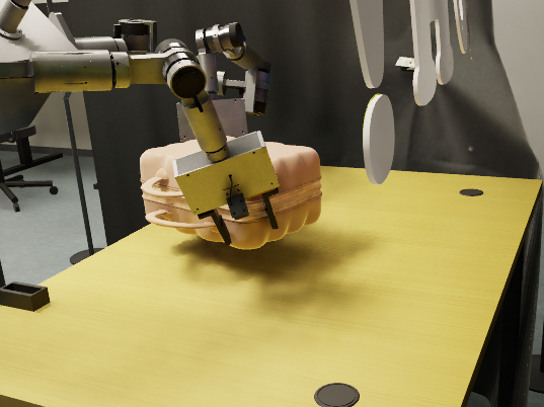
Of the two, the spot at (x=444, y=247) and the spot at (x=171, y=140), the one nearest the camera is the spot at (x=444, y=247).
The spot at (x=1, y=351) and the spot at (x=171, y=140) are 1517 mm apart.
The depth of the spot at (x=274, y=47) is 2136 mm.
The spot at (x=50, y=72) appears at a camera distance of 847 mm.
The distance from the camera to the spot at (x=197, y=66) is 893 mm.
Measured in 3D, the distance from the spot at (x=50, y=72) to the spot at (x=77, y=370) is 398 mm.
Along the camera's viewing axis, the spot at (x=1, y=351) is 976 mm out.
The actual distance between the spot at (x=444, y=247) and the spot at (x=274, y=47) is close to 1120 mm.
